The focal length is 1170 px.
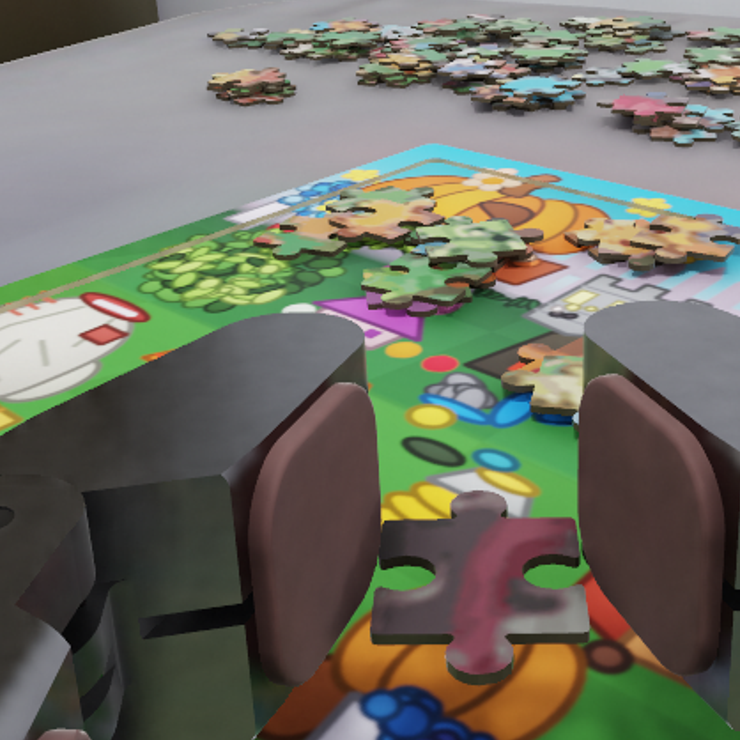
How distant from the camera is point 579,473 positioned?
149 millimetres

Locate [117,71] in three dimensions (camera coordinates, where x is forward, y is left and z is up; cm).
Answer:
(58.2, 12.6, 14.9)

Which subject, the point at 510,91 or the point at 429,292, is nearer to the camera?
the point at 429,292

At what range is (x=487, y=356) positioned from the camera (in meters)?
0.272

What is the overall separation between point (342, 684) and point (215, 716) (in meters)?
0.052

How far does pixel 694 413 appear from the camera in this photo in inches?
4.88

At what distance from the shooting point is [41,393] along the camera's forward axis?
0.269 meters

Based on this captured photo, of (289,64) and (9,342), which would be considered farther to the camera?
(289,64)

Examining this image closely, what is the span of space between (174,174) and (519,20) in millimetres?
271

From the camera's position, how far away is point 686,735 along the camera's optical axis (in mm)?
164

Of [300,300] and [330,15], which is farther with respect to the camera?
[330,15]

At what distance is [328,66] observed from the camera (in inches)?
22.51

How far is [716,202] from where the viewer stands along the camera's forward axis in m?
0.366

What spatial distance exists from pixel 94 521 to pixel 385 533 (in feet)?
0.181

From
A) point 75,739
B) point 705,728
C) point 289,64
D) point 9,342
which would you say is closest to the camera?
point 75,739

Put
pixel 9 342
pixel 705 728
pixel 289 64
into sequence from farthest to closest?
pixel 289 64, pixel 9 342, pixel 705 728

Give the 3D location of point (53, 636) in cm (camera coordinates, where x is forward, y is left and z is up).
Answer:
(9.2, 2.4, -2.0)

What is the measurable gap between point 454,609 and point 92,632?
2.03 inches

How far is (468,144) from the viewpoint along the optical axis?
1.440 ft

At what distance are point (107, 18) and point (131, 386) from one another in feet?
2.514

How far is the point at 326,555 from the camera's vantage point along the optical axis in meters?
0.137

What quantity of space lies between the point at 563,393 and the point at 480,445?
23 mm

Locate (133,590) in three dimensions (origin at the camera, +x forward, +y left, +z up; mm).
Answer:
(121, 24, -22)
